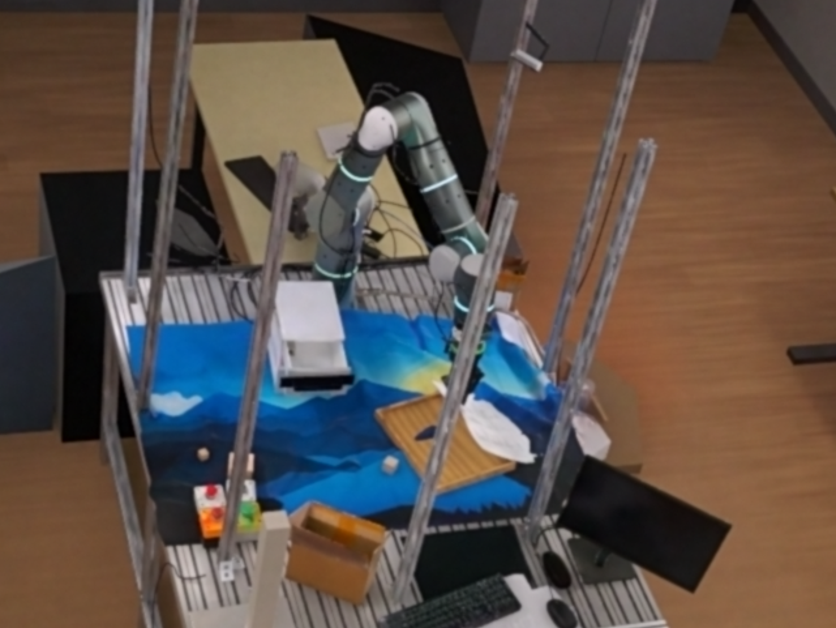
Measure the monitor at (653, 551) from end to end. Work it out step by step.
Actual span ≈ 40.0 cm
Endpoints: (562, 507), (704, 576)
Span in pixels = √((704 − 562)² + (576 − 507)²) = 158 px
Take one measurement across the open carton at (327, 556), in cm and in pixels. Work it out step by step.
Actual span ≈ 20.8 cm
Endpoints: (315, 589), (344, 513)
Span in pixels = √((344 − 315)² + (589 − 513)²) = 81 px
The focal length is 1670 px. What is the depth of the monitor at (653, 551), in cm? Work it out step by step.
Depth = focal length × actual span ÷ span in pixels = 1670 × 40.0 ÷ 158 = 422.8 cm
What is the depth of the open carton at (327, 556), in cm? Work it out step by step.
Depth = focal length × actual span ÷ span in pixels = 1670 × 20.8 ÷ 81 = 428.8 cm
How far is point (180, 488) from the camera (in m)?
4.29
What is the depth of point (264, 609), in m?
3.77
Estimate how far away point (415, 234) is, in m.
5.26
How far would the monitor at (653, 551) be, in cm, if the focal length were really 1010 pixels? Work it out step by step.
Depth = focal length × actual span ÷ span in pixels = 1010 × 40.0 ÷ 158 = 255.7 cm
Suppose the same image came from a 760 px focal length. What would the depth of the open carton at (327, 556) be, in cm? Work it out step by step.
Depth = focal length × actual span ÷ span in pixels = 760 × 20.8 ÷ 81 = 195.2 cm
